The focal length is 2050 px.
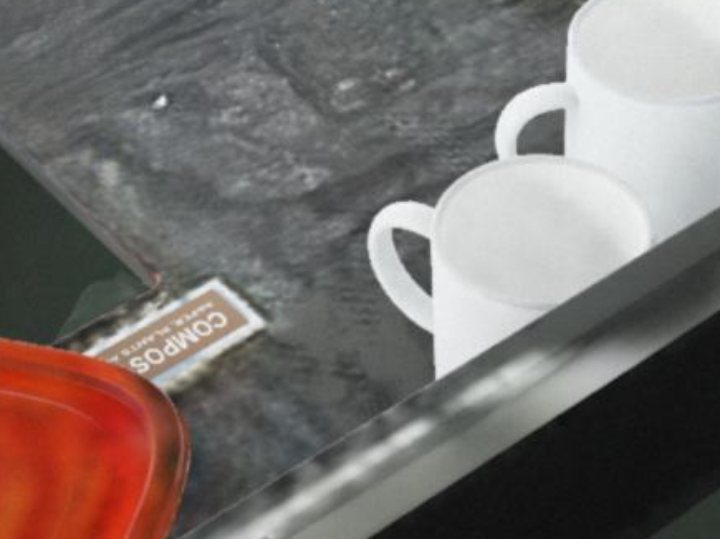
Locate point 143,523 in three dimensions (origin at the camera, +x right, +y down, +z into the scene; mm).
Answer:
(-70, 83, 667)

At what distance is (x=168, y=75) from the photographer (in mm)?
923

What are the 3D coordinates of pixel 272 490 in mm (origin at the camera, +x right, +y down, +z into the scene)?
(-26, 66, 616)

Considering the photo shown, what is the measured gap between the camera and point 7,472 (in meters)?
0.691

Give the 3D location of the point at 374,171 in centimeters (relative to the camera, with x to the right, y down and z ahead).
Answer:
(0.6, -4.2, 87.3)

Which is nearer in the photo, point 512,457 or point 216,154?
point 512,457

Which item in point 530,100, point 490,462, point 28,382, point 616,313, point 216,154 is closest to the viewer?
point 490,462

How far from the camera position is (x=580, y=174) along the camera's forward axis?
74.1 centimetres

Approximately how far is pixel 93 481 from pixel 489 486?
14.0 centimetres

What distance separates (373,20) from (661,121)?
21.8 centimetres

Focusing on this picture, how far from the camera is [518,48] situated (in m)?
0.932

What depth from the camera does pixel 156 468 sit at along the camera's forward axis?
683 mm

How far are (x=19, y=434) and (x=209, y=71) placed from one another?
269 millimetres

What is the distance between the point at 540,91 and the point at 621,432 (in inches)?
6.82

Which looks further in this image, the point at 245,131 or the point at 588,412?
the point at 245,131

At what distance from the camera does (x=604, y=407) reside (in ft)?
2.138

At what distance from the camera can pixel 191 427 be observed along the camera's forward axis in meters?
0.771

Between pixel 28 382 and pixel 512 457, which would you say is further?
pixel 28 382

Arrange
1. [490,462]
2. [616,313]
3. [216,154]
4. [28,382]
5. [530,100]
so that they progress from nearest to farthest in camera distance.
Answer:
[490,462] < [616,313] < [28,382] < [530,100] < [216,154]

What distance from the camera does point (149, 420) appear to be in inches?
27.58

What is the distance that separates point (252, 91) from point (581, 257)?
211mm

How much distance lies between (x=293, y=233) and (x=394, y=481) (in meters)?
0.245

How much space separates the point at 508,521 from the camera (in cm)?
65.2
